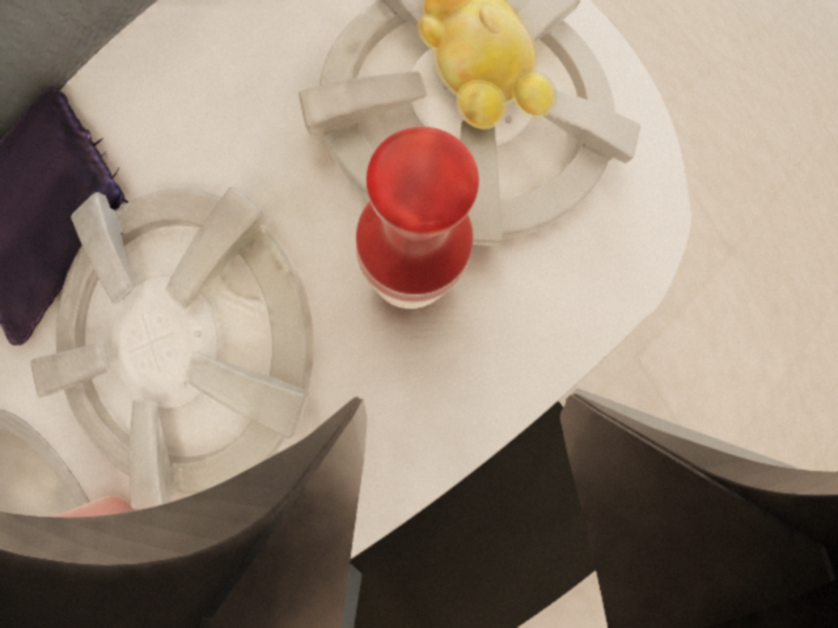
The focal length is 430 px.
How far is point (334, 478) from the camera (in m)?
0.078
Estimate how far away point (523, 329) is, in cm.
17.2
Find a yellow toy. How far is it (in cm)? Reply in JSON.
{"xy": [498, 71], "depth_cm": 13.2}
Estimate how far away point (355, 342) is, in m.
0.170
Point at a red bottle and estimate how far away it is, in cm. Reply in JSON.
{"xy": [427, 253], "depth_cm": 9.0}
